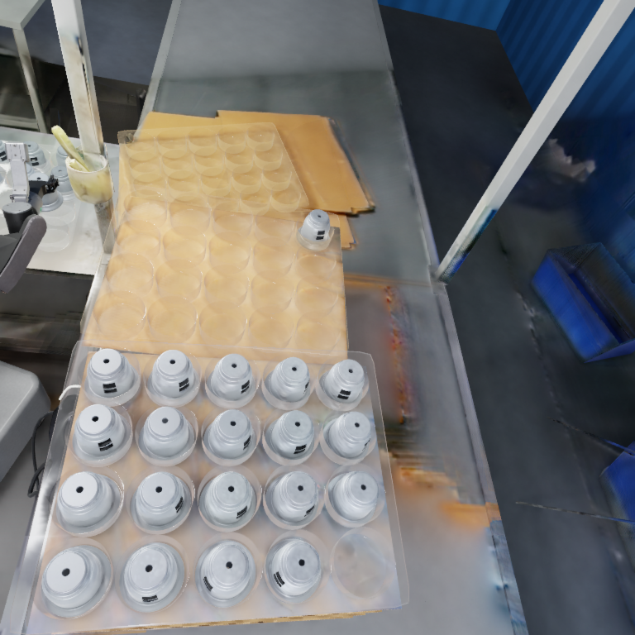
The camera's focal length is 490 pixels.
A string stretched from the stepped grey cup @ column 146, row 595 to the grey upright post @ column 71, row 41 would measure 0.99 meters.
Point column 141, row 119 appears at a camera distance of 1.82 meters.
Point column 303, row 187 and point column 506, row 586 are 1.35 meters apart.
The camera is separated from the stepped grey cup @ column 146, row 595 by 0.66 meters.
Point column 141, row 119 lies at a distance from point column 414, row 515 of about 1.63 meters.
Point column 375, row 141 and point column 346, row 20 are 1.03 meters apart.
Measured from the camera, the grey upright post @ column 71, row 41 is 0.95 meters away.
